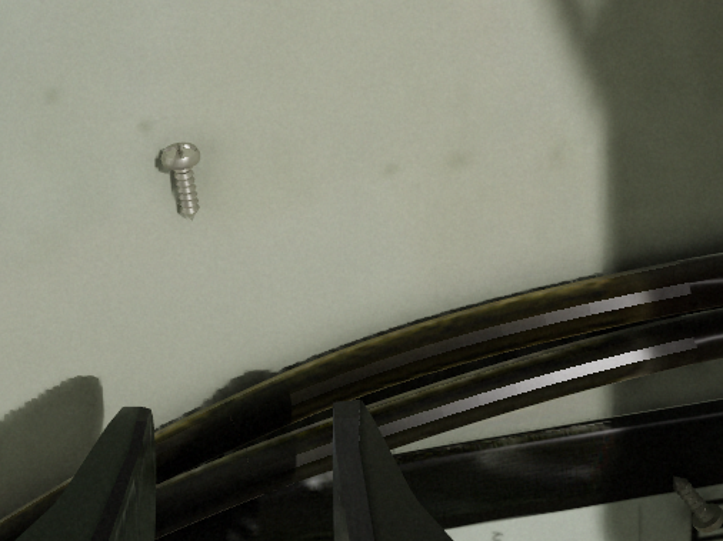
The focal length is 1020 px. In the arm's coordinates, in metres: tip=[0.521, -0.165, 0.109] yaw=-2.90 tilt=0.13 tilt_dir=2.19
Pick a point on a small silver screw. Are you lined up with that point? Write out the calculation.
Small silver screw: pixel (180, 152)
Going straight down, the gripper lands at: (247, 342)
Offset right in the image ≈ -0.011 m
Offset up in the image ≈ 0.041 m
Image right, in the arm's axes = (cos(yaw), sin(yaw)) = (cos(-2.90), sin(-2.90)) = (-0.971, -0.239)
Image up, in the arm's axes = (-sin(yaw), cos(yaw)) = (0.239, -0.971)
Move = offset right × image right + offset up × image up = -0.011 × (-0.971, -0.239) + 0.041 × (0.239, -0.971) = (0.020, -0.037) m
New position = tip + move = (0.521, -0.165) + (0.020, -0.037) = (0.541, -0.202) m
Length of the move = √(0.020² + (-0.037)²) = 0.042 m
Lined up (within 0.02 m)? 0.042 ≥ 0.02, so no
